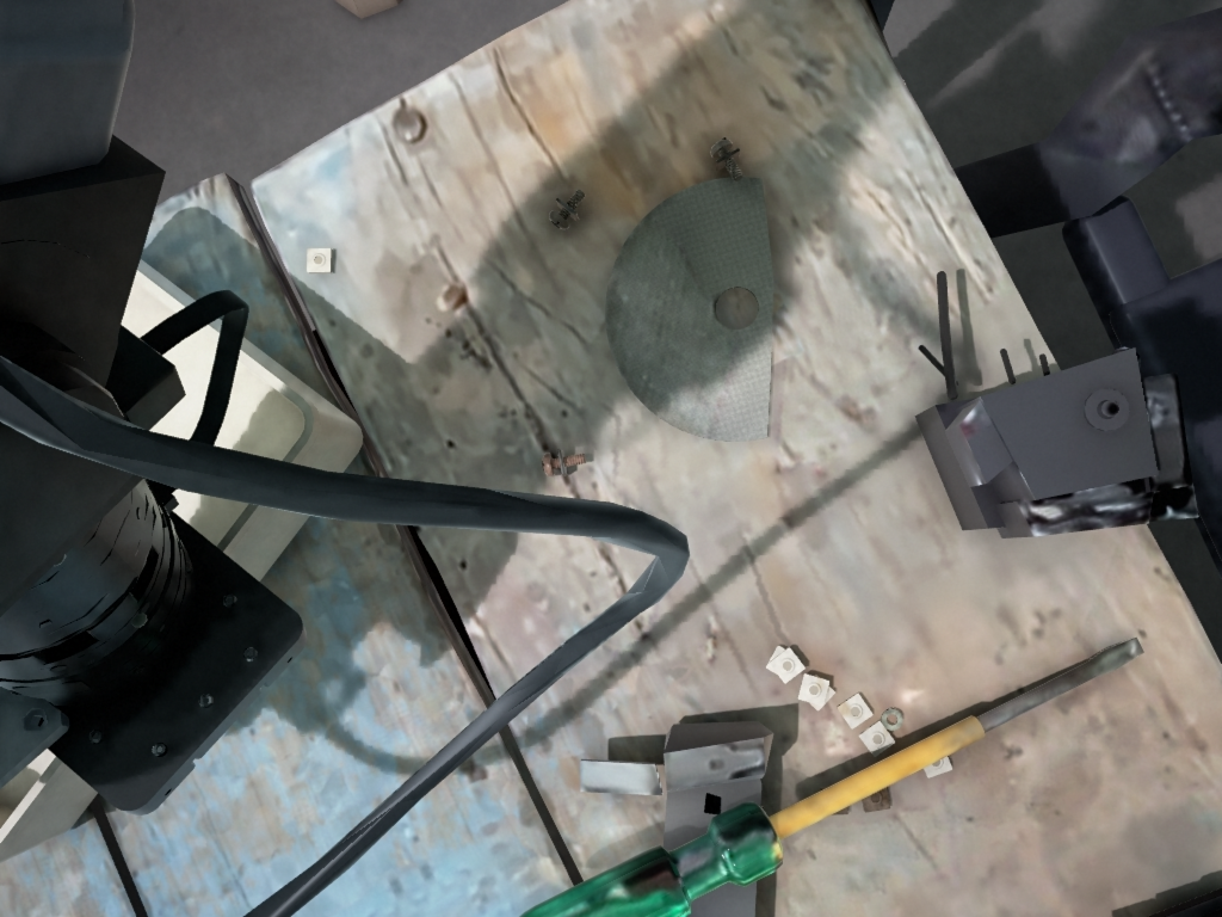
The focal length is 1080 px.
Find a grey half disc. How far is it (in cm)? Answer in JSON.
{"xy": [670, 302], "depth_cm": 40.0}
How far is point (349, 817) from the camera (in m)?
0.398
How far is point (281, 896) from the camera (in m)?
0.260
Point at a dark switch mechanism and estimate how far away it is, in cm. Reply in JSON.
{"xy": [1062, 444], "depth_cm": 32.5}
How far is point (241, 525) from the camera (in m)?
0.345
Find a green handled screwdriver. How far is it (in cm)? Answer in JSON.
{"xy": [684, 878], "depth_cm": 34.3}
